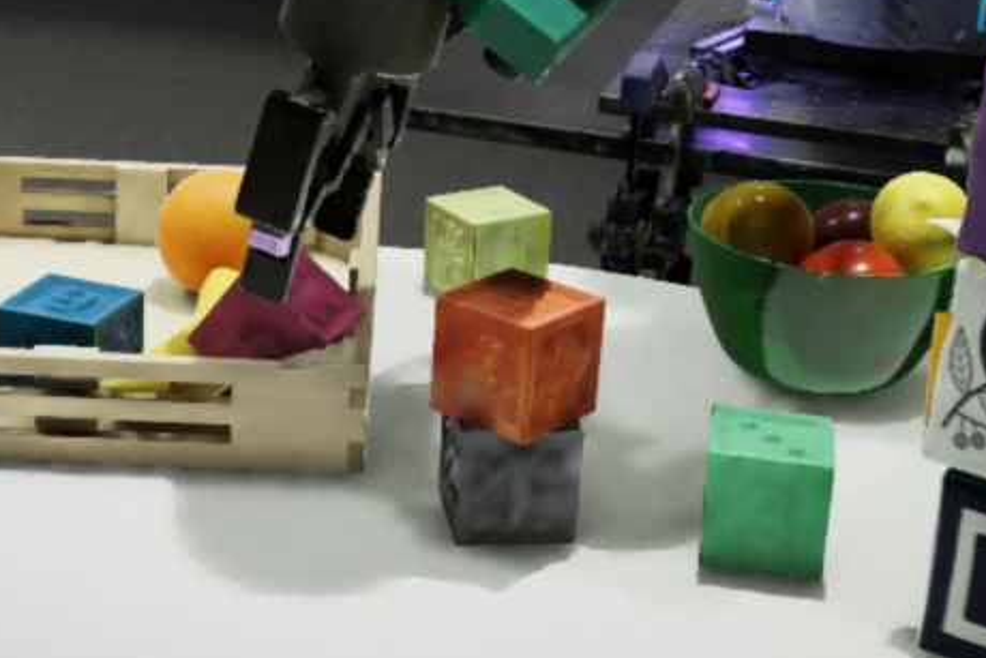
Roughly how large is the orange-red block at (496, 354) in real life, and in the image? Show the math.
True size ≈ 7.3 cm
Opposite edges: (433, 348), (599, 364)
Apparent size = √((599 - 433)² + (364 - 348)²) = 167 px
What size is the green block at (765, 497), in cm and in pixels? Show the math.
True size ≈ 7.4 cm
Opposite edges: (757, 573), (776, 411)
Apparent size = √((776 - 757)² + (573 - 411)²) = 163 px
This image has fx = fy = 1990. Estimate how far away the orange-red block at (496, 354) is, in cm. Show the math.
Distance from the camera = focal length × true size / apparent size = 1990 × 7.3 / 167 = 87.0 cm
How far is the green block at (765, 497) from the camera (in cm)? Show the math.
Distance from the camera = focal length × true size / apparent size = 1990 × 7.4 / 163 = 90.3 cm
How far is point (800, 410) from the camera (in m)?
1.023
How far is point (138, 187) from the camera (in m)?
1.184
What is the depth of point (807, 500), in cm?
84.2
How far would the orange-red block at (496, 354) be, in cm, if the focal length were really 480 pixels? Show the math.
Distance from the camera = focal length × true size / apparent size = 480 × 7.3 / 167 = 21.0 cm
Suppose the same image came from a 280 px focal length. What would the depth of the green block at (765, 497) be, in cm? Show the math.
Distance from the camera = focal length × true size / apparent size = 280 × 7.4 / 163 = 12.7 cm
